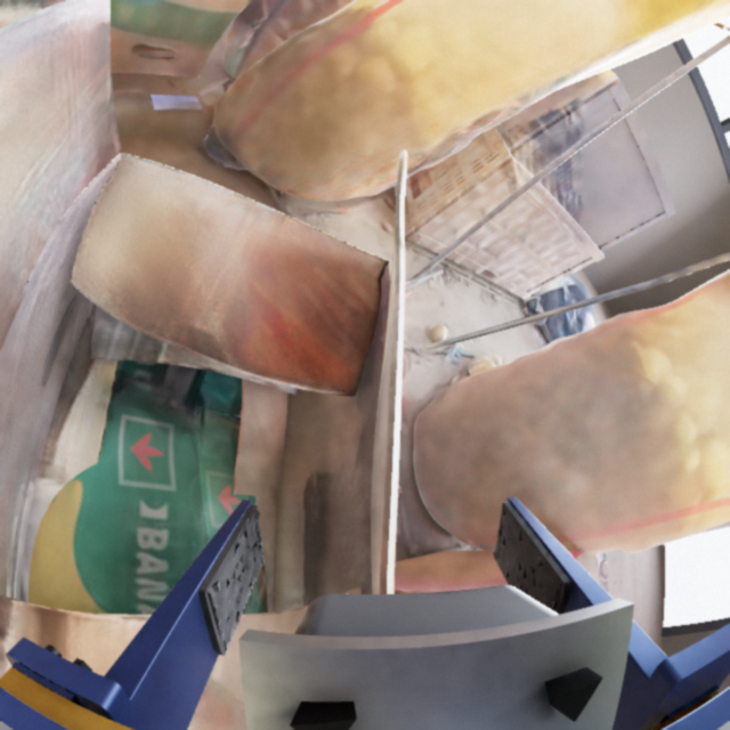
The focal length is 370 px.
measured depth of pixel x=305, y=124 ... 40.8cm
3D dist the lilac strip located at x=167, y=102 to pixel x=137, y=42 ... 14.4cm
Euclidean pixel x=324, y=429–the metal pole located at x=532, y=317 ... 40.8cm
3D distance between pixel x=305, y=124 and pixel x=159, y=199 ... 27.5cm
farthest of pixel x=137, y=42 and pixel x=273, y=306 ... pixel x=137, y=42
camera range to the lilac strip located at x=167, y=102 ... 50.2cm
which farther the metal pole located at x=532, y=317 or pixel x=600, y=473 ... the metal pole located at x=532, y=317
